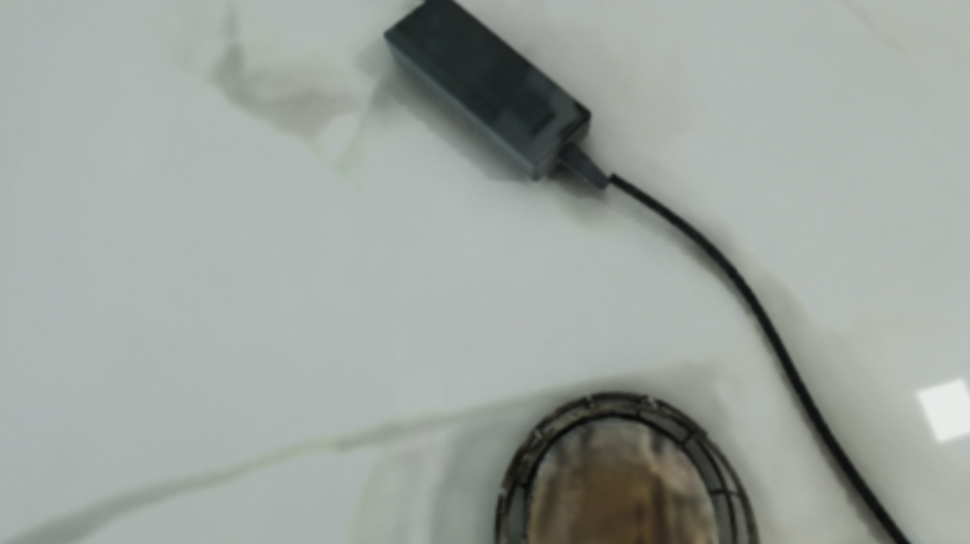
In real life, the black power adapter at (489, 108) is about 152 mm long.
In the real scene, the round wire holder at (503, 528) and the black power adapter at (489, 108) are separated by 209 mm, point to point.
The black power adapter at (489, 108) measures 50 mm across.
